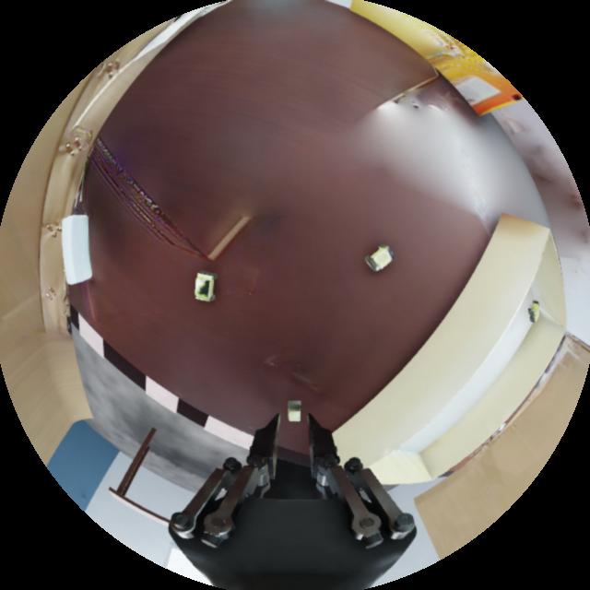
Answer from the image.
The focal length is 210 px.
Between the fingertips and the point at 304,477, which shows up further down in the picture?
In the picture, the point at 304,477 appears further down.
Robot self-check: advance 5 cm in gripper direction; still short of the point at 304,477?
yes
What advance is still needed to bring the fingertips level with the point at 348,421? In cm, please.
1.0 cm.
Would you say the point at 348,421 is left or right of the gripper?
Going by the photo, right.
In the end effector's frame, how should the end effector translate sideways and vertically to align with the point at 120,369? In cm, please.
Move 18.4 cm left and 1.8 cm up.
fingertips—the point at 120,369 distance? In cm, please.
About 18.5 cm straight-line.
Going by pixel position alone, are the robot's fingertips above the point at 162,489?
Yes.
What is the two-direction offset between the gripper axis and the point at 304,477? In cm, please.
Go 1.7 cm right and 20.3 cm down.
